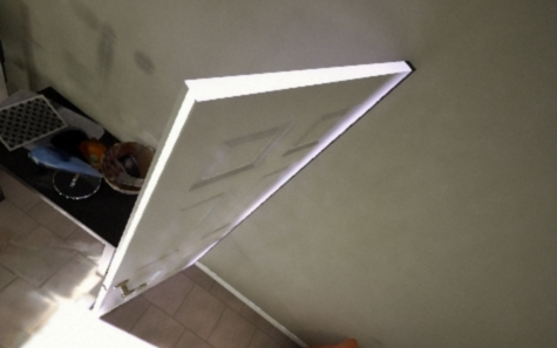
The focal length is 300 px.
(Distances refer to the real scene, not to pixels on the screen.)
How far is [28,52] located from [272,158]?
5.281 feet

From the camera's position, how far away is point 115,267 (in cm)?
93.6

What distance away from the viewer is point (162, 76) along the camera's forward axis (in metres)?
1.297

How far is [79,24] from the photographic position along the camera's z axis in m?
1.286

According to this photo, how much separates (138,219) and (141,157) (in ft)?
3.556

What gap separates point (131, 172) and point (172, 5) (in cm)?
86.6

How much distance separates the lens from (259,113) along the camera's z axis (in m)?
0.519

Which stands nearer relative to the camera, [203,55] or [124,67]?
[203,55]

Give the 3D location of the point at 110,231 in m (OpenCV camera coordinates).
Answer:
(-0.843, 0.287, 1.415)

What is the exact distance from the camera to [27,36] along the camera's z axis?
1.455 metres

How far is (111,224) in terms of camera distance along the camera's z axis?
143.5cm

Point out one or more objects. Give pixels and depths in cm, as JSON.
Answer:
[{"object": "glass pot lid", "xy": [85, 188], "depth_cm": 143.3}, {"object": "checkered board", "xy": [38, 123], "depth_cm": 145.7}, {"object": "blue cloth", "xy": [47, 158], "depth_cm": 139.2}, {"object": "door", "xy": [198, 182], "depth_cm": 67.3}]

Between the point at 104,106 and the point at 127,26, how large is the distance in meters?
0.536

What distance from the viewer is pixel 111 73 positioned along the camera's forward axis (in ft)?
4.577

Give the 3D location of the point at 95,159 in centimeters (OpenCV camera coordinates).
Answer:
(-98.9, -7.6, 153.0)

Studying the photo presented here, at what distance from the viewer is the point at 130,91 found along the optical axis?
1426mm

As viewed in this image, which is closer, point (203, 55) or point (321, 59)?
point (321, 59)

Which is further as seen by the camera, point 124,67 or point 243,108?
point 124,67
